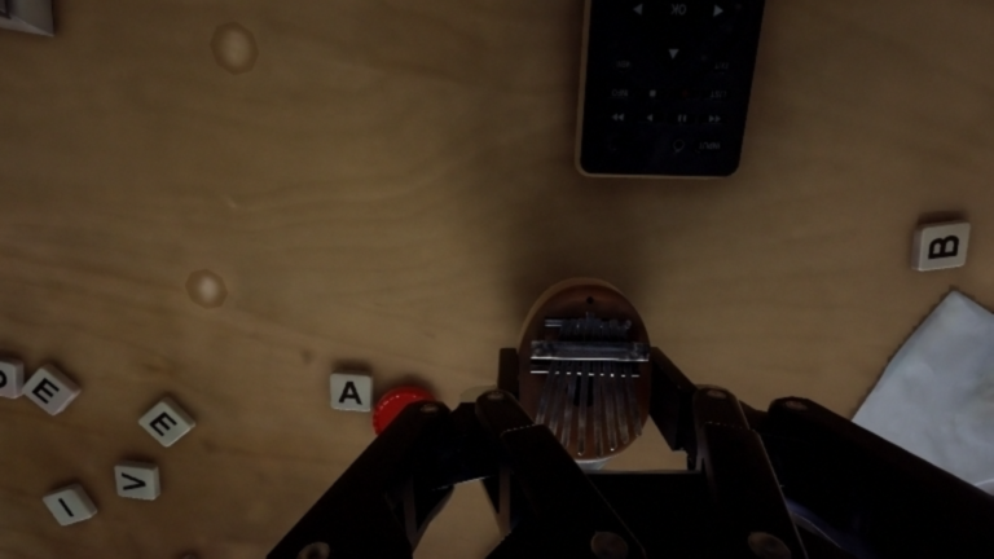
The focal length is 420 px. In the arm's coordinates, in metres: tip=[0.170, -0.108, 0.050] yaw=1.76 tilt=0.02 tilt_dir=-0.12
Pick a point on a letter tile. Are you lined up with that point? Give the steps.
Letter tile: pixel (945, 242)
Where the gripper would land: (569, 346)
Offset right in the picture ≈ 0.149 m
Offset up in the picture ≈ 0.046 m
Picture right, in the arm's axes = (cos(yaw), sin(yaw)) = (cos(1.76), sin(1.76)) = (-0.188, 0.982)
Picture up, in the arm's axes = (-sin(yaw), cos(yaw)) = (-0.982, -0.188)
Move = offset right * picture right + offset up * picture up = 0.149 * (-0.188, 0.982) + 0.046 * (-0.982, -0.188) = (-0.073, 0.138) m
Goal = tip + move = (0.170, -0.108) + (-0.073, 0.138) = (0.097, 0.030) m
Length of the move = sqrt((-0.073)^2 + 0.138^2) = 0.156 m
Lined up (within 0.02 m)? 0.156 >= 0.02, so no
